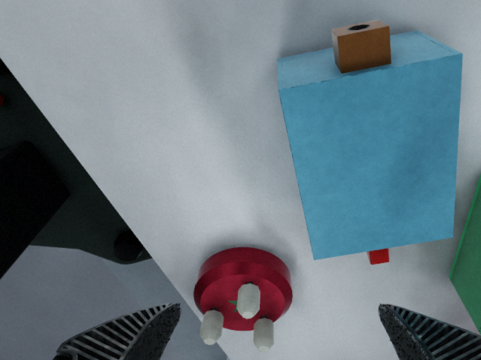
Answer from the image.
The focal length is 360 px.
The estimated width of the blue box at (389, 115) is 79 millimetres.
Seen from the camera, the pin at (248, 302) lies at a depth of 234 millimetres.
